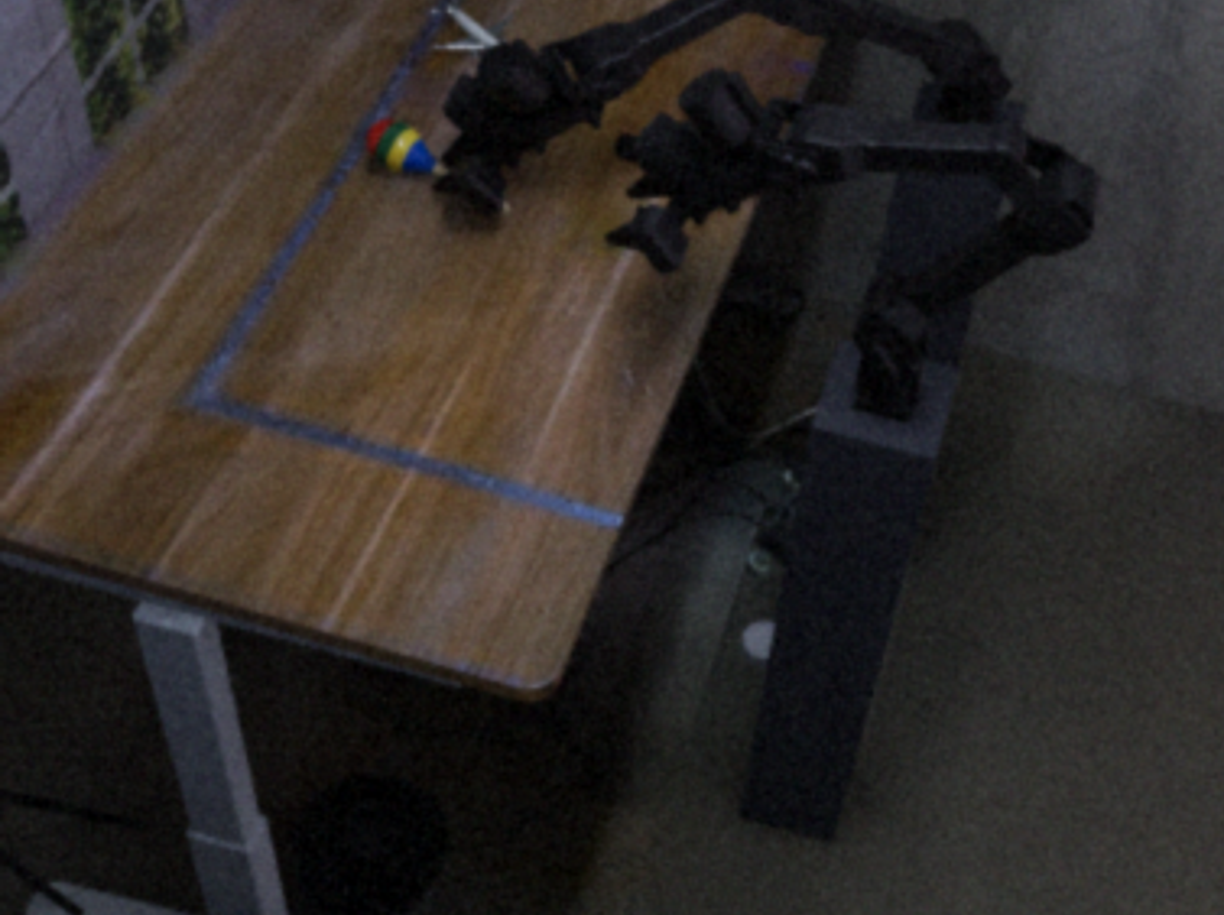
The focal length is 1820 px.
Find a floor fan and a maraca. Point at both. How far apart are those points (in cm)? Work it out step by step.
Floor fan: pixel (387, 864), depth ≈ 241.0 cm
Maraca: pixel (381, 147), depth ≈ 209.9 cm
Gap in the image plane ≈ 90.6 cm
Depth gap = 241.0 − 209.9 = 31.1 cm
Total distance = √(gap in the image plane² + depth gap²) = √(90.6² + 31.1²) = 95.8 cm
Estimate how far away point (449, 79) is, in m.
2.259
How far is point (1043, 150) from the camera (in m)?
1.751
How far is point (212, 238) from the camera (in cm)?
203.0
